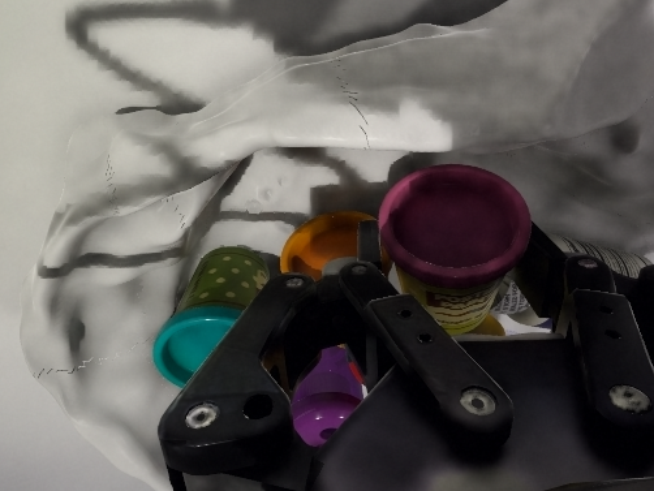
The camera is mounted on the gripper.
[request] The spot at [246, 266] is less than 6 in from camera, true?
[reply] No
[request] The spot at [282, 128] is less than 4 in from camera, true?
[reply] No
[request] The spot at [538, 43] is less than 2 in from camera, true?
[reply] No
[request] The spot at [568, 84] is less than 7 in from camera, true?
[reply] Yes
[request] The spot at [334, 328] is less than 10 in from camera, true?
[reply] Yes
